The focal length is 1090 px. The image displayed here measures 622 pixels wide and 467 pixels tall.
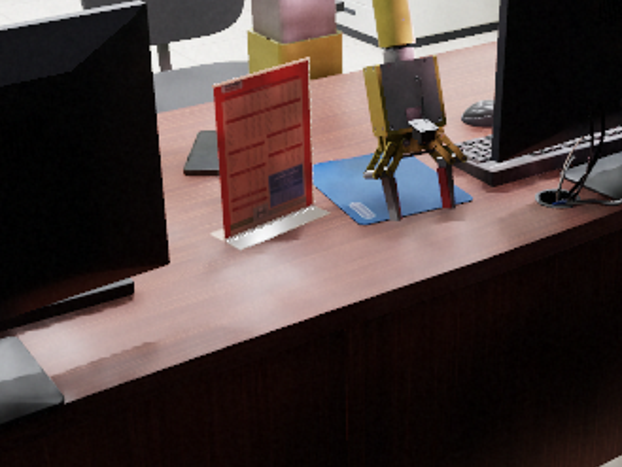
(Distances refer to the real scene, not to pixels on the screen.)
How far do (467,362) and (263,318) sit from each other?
1.068 ft

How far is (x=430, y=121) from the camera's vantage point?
4.611ft

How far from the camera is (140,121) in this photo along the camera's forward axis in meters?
1.096

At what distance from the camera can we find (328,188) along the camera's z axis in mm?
1549

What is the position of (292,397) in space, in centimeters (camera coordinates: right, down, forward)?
(-2.1, 19.0, 127.6)

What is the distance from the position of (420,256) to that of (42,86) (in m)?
0.547

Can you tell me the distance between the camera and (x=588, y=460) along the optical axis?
165.8 cm

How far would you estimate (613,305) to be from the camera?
5.090ft

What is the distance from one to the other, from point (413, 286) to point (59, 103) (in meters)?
0.490

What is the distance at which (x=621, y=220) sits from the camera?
1.472 metres

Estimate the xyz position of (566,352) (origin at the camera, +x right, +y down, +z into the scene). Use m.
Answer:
(0.361, 0.169, 1.530)

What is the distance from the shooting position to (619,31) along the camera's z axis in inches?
55.94

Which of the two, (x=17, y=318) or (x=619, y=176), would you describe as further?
(x=619, y=176)

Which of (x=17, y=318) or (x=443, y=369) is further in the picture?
(x=443, y=369)

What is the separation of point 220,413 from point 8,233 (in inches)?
12.96

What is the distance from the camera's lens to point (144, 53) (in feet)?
3.526

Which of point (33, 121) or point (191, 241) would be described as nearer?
point (33, 121)
